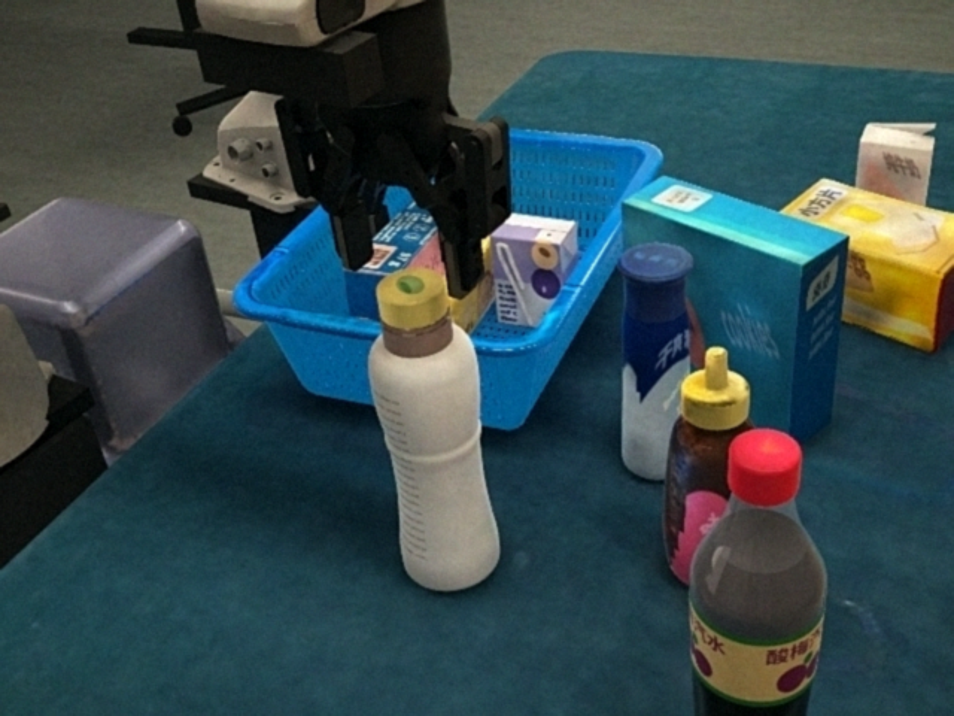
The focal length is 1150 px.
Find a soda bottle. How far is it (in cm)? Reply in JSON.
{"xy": [750, 548], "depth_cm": 50.1}
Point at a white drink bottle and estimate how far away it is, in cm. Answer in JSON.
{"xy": [424, 387], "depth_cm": 66.5}
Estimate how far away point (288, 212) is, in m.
1.227
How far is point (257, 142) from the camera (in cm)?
120.9
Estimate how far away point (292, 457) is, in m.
0.898
